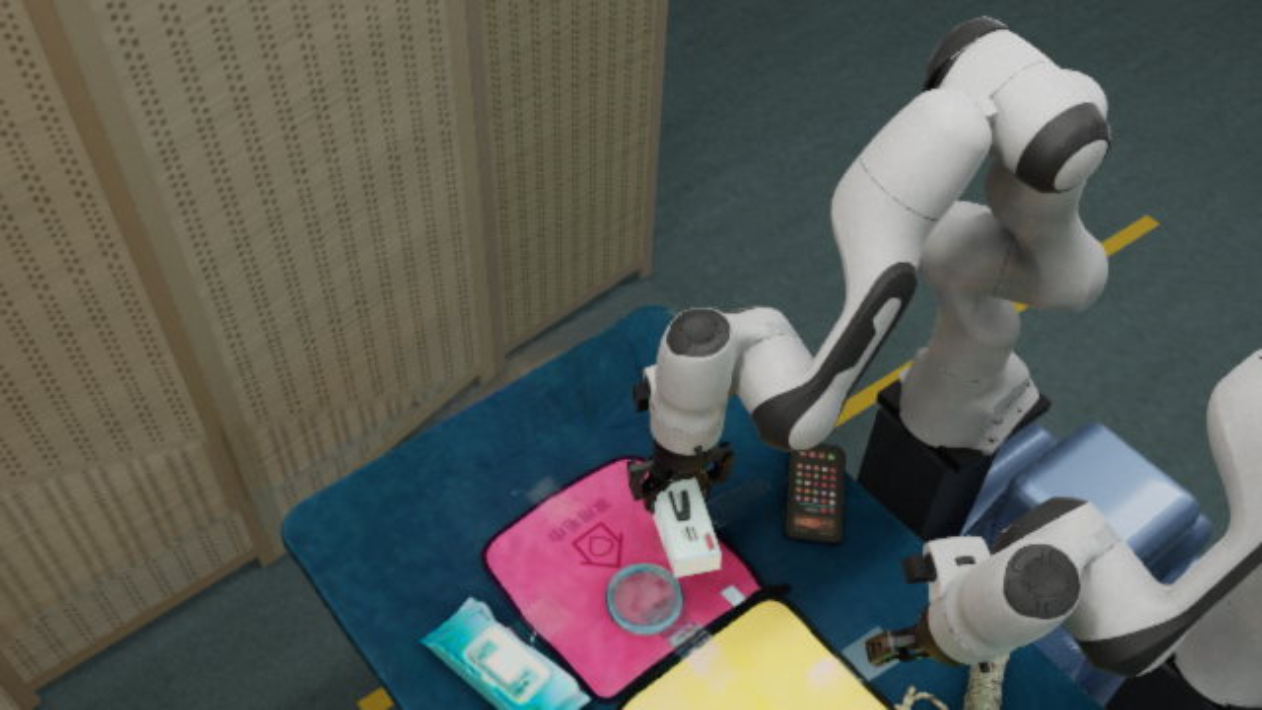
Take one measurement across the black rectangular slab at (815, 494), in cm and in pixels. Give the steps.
Actual span ≈ 8.4 cm
Endpoints: (785, 493), (843, 495)
Span in the image = √((843 - 785)² + (495 - 493)²) = 58 px
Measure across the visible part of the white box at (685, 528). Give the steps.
Actual span ≈ 6.7 cm
Endpoints: (660, 537), (709, 521)
Span in the image = √((709 - 660)² + (537 - 521)²) = 52 px
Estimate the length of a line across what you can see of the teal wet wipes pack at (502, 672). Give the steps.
Actual span ≈ 8.2 cm
Endpoints: (483, 695), (528, 645)
Span in the image = √((528 - 483)² + (695 - 645)²) = 67 px
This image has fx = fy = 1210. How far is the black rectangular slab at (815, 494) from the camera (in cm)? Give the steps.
Distance = focal length × actual span / span in the image = 1210 × 8.4 / 58 = 175.2 cm
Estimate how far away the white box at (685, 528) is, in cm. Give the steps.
Distance = focal length × actual span / span in the image = 1210 × 6.7 / 52 = 155.9 cm
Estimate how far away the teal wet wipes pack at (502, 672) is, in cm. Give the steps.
Distance = focal length × actual span / span in the image = 1210 × 8.2 / 67 = 148.1 cm
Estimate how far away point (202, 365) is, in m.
2.000
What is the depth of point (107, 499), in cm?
205.2
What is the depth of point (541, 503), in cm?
170.7
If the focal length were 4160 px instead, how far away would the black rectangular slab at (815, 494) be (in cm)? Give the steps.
Distance = focal length × actual span / span in the image = 4160 × 8.4 / 58 = 602.5 cm
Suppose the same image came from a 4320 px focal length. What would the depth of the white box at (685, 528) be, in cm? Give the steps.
Distance = focal length × actual span / span in the image = 4320 × 6.7 / 52 = 556.6 cm
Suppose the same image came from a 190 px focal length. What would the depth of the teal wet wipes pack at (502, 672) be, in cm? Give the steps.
Distance = focal length × actual span / span in the image = 190 × 8.2 / 67 = 23.3 cm
